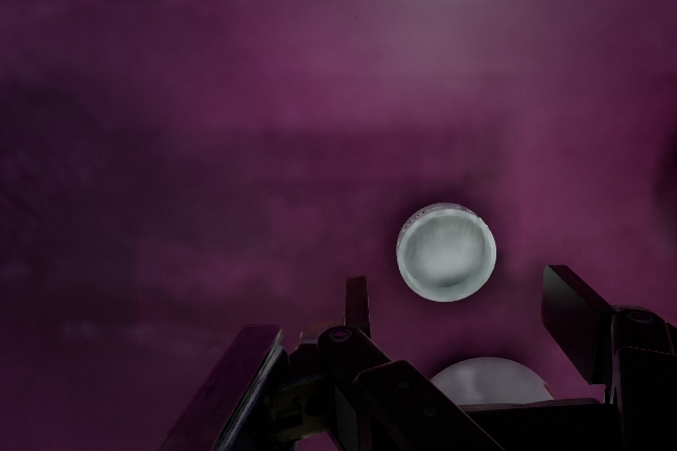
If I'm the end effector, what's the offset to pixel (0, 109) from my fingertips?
left 167 millimeters, up 59 millimeters, forward 41 millimeters
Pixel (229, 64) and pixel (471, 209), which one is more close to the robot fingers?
pixel (471, 209)
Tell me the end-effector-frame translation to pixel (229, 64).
left 80 millimeters, up 75 millimeters, forward 41 millimeters
